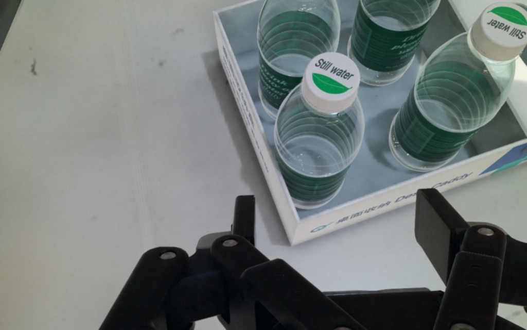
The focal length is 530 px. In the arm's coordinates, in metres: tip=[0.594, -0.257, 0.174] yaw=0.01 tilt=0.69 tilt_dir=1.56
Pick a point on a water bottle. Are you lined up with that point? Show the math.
Water bottle: pixel (457, 84)
Going straight down, the gripper lands at: (296, 286)
Gap right in the image ≈ 0.103 m
Gap up in the image ≈ 0.107 m
Image right, in the arm's axes = (cos(yaw), sin(yaw)) = (cos(0.01), sin(0.01)) = (1.000, 0.010)
Image up, in the arm's axes = (-sin(yaw), cos(yaw)) = (-0.010, 1.000)
Move = gap right × image right + gap up × image up = 0.103 × (1.000, 0.010) + 0.107 × (-0.010, 1.000) = (0.102, 0.108) m
New position = tip + move = (0.594, -0.257) + (0.102, 0.108) = (0.696, -0.149) m
Length of the move = √(0.102² + 0.108²) = 0.149 m
Lined up (within 0.02 m)? 0.149 ≥ 0.02, so no
